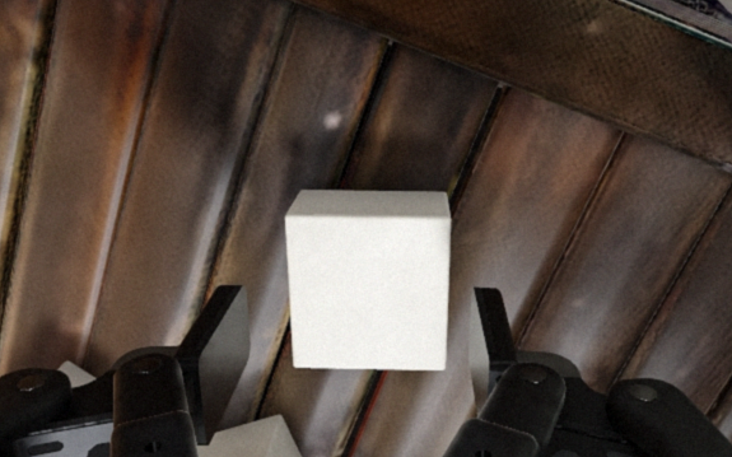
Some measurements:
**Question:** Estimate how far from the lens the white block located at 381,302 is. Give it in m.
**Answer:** 0.181 metres

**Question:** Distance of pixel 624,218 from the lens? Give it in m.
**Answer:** 0.193 metres

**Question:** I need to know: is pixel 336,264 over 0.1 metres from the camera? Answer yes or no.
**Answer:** yes

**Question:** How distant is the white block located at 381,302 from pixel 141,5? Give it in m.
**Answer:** 0.111 metres

